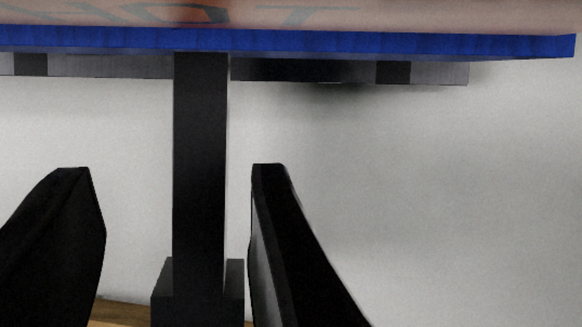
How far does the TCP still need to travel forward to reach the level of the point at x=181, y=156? 1.7 cm.
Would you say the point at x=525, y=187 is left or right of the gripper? Right.
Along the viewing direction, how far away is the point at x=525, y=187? 15.2 cm.
